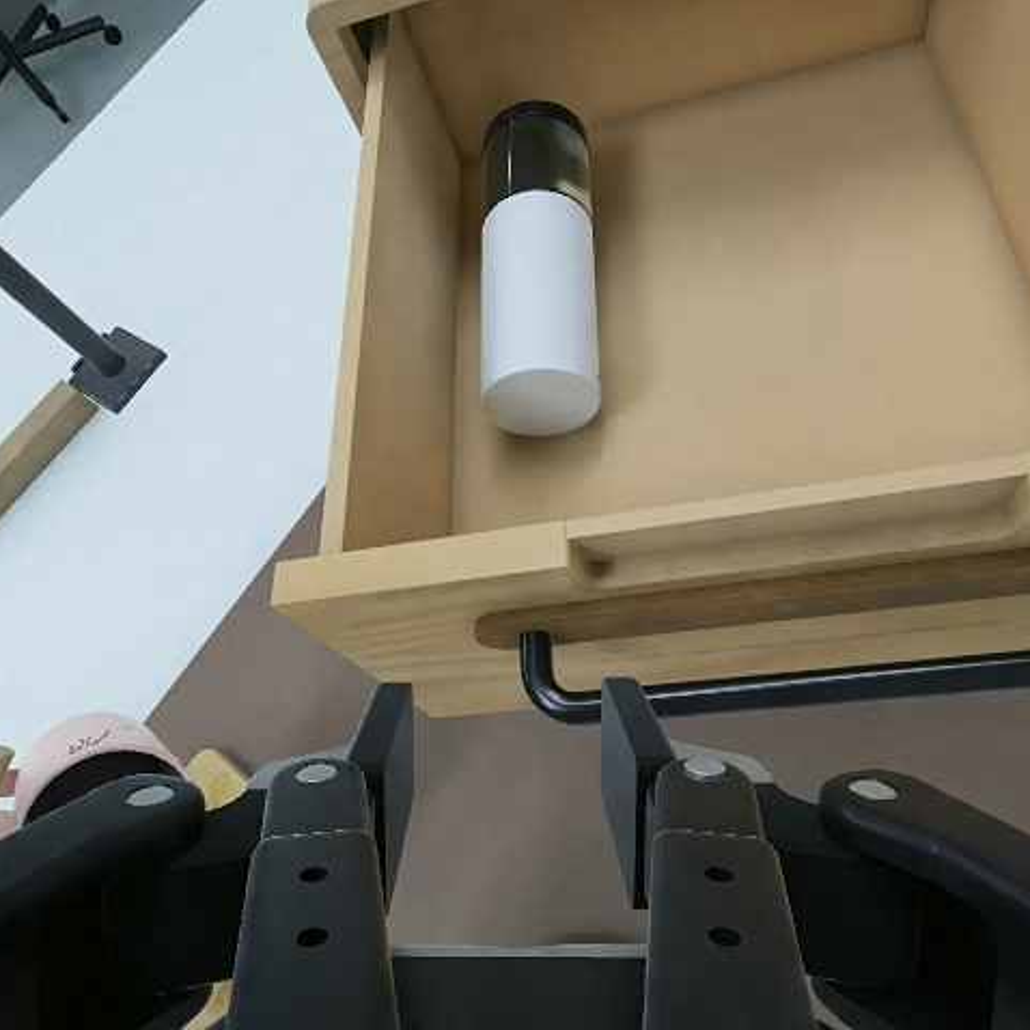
the white cylinder bottle width estimate	5.6 cm
camera-to-white cylinder bottle distance	38.4 cm
